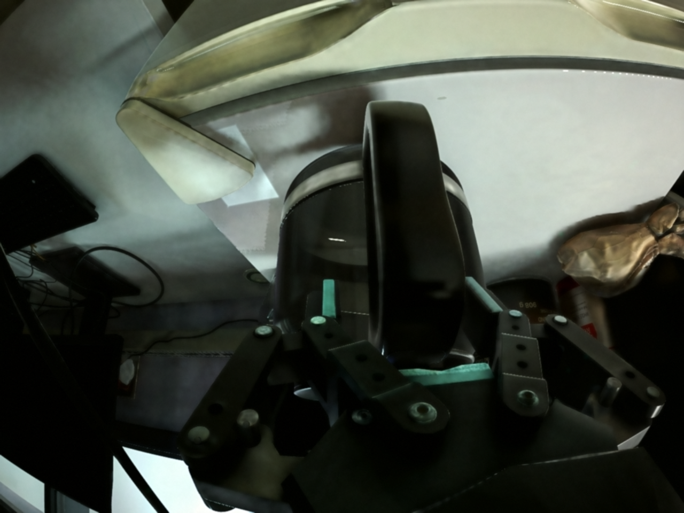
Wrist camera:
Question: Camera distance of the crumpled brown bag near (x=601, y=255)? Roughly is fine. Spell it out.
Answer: twelve inches

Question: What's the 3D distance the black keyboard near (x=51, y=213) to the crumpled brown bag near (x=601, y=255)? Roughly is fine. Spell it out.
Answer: thirty-one inches

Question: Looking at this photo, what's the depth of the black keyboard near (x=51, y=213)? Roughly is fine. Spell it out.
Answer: eighteen inches

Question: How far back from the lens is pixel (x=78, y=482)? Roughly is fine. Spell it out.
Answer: seventeen inches

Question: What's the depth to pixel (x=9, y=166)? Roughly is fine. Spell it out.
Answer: fifteen inches

